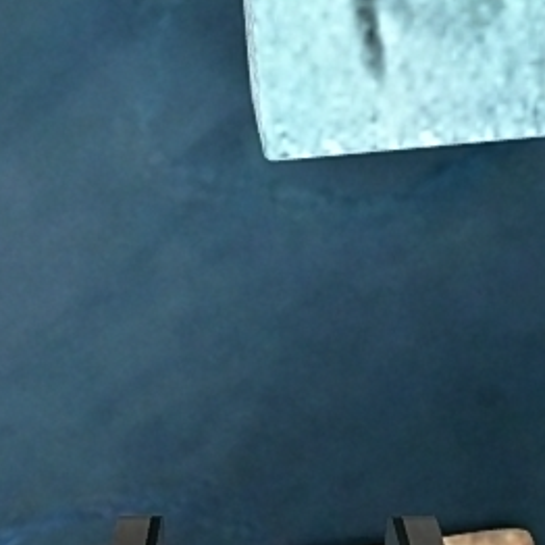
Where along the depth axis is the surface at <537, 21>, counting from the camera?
227 mm
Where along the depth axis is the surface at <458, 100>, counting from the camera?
232 mm
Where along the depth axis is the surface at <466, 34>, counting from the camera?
227 mm
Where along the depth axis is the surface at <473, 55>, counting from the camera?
228 mm
